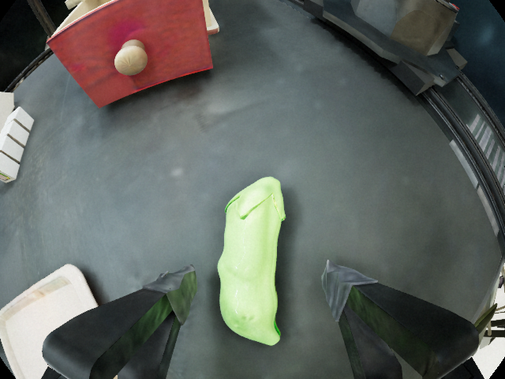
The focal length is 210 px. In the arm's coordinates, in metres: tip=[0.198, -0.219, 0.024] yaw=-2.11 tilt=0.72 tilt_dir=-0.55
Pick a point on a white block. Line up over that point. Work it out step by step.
White block: pixel (24, 135)
Spot straight below the gripper: (258, 269)
Error right in the picture ≈ -0.300 m
Error up in the picture ≈ 0.122 m
Picture right, in the arm's axes = (cos(yaw), sin(yaw)) = (cos(-2.11), sin(-2.11)) = (-0.513, -0.858)
Picture up, in the arm's axes = (-sin(yaw), cos(yaw)) = (0.858, -0.513)
Move = error right × picture right + error up × picture up = -0.300 × (-0.513, -0.858) + 0.122 × (0.858, -0.513) = (0.259, 0.195) m
Goal = tip + move = (0.198, -0.219) + (0.259, 0.195) = (0.457, -0.024) m
Distance to move = √(0.259² + 0.195²) = 0.324 m
Already lined up (within 0.02 m)? 0.324 ≥ 0.02, so no
